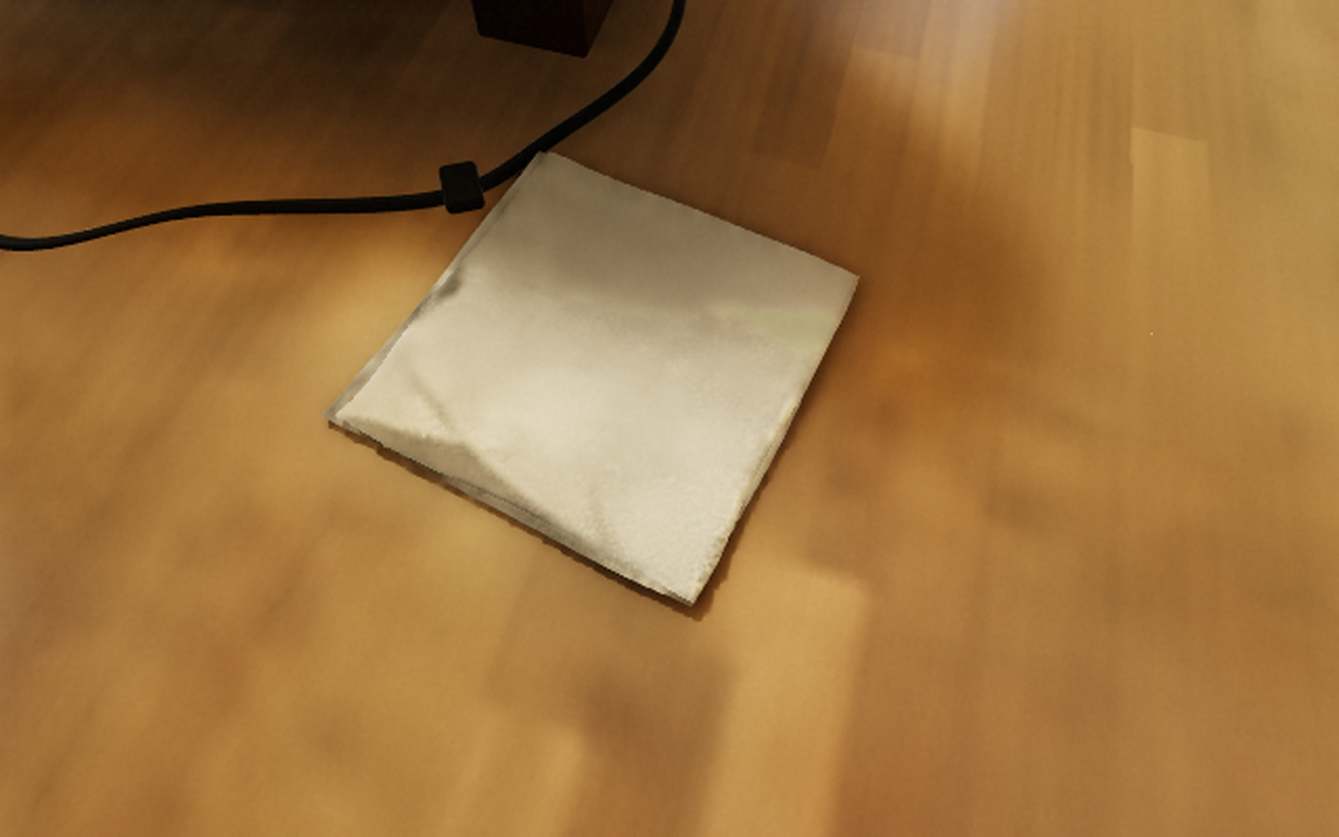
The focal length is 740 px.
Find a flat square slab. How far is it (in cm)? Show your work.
Position in the image: (547, 379)
Endpoints: (445, 270), (778, 446)
Size in the image = √((778 - 445)² + (446 - 270)²) = 377 px
True size ≈ 24.9 cm
Depth = focal length · true size / size in the image = 740 · 24.9 / 377 = 48.9 cm
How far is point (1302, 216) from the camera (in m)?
0.549
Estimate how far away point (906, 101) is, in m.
0.594
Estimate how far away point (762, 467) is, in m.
0.443
